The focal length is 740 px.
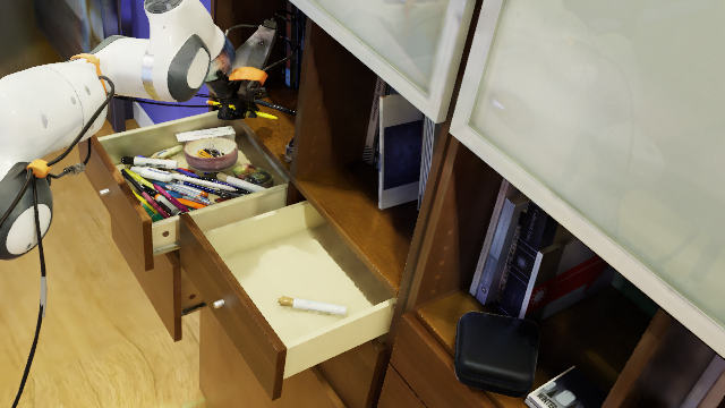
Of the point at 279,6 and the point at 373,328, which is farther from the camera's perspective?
the point at 279,6

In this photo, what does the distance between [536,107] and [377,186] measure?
0.613 meters

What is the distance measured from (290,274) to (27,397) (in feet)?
4.126

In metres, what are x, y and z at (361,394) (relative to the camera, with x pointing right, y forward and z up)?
(-0.001, 1.383, -0.358)

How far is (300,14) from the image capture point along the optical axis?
1.572m

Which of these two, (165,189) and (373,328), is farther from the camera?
(165,189)

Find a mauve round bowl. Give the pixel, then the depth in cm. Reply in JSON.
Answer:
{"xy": [189, 153], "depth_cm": 157.9}

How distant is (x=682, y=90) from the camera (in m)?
0.689

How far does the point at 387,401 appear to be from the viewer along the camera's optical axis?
4.299 feet

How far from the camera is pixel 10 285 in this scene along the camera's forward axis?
2.509 meters

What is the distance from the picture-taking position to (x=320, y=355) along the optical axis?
4.024 feet

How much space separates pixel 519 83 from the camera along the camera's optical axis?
2.803 feet

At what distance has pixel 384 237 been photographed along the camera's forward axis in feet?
4.313

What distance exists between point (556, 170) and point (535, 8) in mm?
182

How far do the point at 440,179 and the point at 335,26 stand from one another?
0.289 metres

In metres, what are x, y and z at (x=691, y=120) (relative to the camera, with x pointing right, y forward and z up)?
(0.308, 0.690, 0.078)

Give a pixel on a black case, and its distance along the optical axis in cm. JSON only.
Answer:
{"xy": [508, 348], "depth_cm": 109.3}

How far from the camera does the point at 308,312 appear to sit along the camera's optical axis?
4.322 ft

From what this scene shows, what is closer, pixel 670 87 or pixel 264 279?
pixel 670 87
